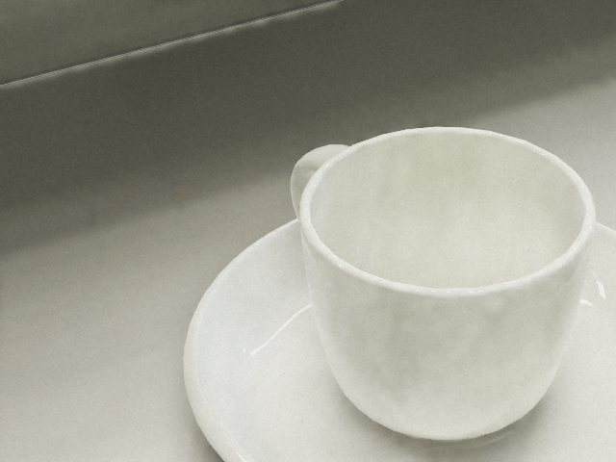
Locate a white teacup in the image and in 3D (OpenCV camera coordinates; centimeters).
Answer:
(455, 296), at (2.8, 1.3, 23.4)

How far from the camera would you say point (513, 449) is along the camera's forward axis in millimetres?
270

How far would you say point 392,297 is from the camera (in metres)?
0.237

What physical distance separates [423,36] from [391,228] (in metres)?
0.161

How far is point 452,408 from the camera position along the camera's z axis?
0.255 m

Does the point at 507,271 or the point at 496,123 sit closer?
the point at 507,271

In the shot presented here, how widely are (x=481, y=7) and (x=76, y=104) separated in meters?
0.153

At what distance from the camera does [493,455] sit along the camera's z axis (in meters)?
0.269

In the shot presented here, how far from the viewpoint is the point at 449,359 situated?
9.61 inches

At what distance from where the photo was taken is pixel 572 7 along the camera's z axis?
0.448m

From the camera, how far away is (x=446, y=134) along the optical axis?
282 mm

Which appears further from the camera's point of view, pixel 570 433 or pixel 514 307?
pixel 570 433

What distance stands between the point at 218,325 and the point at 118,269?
0.058 m

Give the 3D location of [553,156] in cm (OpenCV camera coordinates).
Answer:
(5.5, -1.7, 27.1)

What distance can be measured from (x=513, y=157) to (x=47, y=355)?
128 mm

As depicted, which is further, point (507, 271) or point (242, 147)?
point (242, 147)

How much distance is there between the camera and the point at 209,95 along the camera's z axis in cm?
41.2

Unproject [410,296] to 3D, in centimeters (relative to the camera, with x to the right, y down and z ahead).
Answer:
(2.0, 1.3, 23.5)
